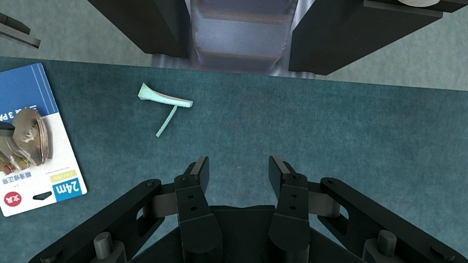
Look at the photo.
<question>What direction, left or right, puts the gripper in line with the point at <439, 109>?
1. left
2. right</question>
<answer>2</answer>
<question>hand lined up w/ the point at <178, 149> to within 0.05m?
1. Yes
2. No</question>
<answer>2</answer>
<question>Along the approach direction, how far is the point at <267, 194> past the fingertips?
1. 0.192m
2. 0.123m</question>
<answer>2</answer>
<question>What horizontal-and-vertical displacement aligns the gripper with the point at <267, 194>?
1. right: 0.050m and down: 0.101m
2. left: 0.050m and down: 0.101m
3. left: 0.050m and up: 0.101m
4. right: 0.050m and up: 0.101m</question>
<answer>1</answer>
<question>What vertical correction in the tool frame aligns the tool tip with the point at <439, 109>?
1. down: 0.034m
2. up: 0.034m</question>
<answer>2</answer>
